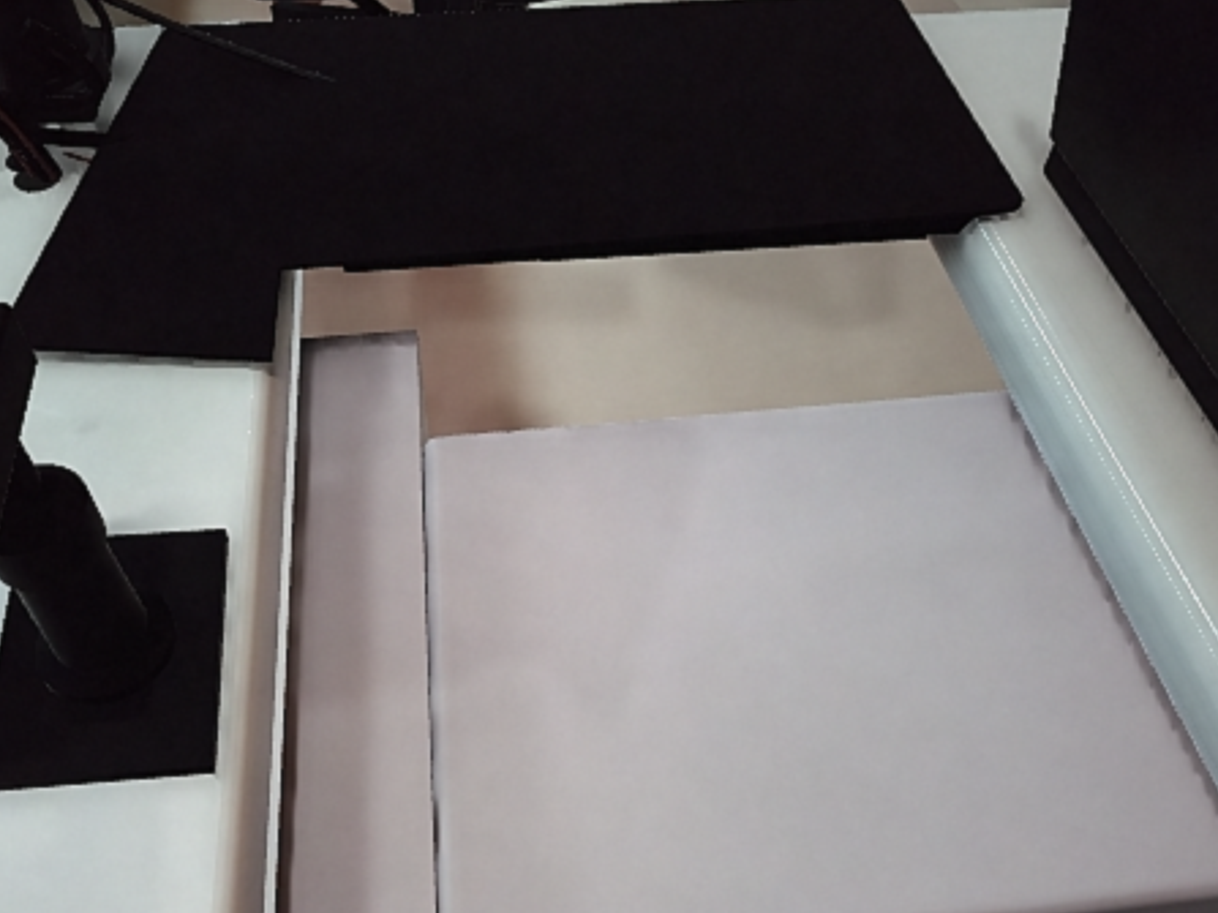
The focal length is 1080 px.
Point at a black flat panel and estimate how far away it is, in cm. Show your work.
Position in the image: (211, 164)
Edges: (68, 201), (997, 153)
Size in the image = √((997 − 68)² + (201 − 153)²) = 930 px
Actual size ≈ 39.1 cm
Distance from the camera = focal length × actual size / size in the image = 1080 × 39.1 / 930 = 45.4 cm
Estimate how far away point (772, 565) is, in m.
0.391
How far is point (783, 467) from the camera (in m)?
0.420
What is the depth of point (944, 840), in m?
0.329
